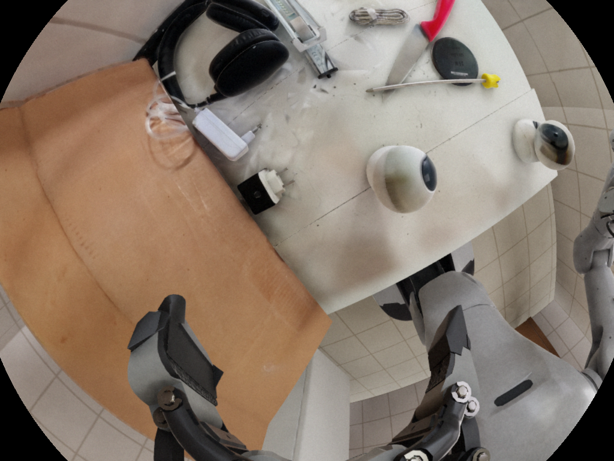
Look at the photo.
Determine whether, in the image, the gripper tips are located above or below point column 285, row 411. In the image, the gripper tips are above point column 285, row 411.
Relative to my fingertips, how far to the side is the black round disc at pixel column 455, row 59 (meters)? From here, 0.220 m right.
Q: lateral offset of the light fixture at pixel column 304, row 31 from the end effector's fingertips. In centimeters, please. Best guess: 1.1 cm left.
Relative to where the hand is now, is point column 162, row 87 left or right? Going by the photo, left.
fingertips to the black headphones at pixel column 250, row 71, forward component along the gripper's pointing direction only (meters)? The black headphones at pixel column 250, row 71 is 0.221 m ahead.
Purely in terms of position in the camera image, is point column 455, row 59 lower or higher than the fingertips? Point column 455, row 59 is higher in the camera image.
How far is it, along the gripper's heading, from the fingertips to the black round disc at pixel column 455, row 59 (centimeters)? Something like 26.4 cm.
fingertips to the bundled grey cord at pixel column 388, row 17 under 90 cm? yes
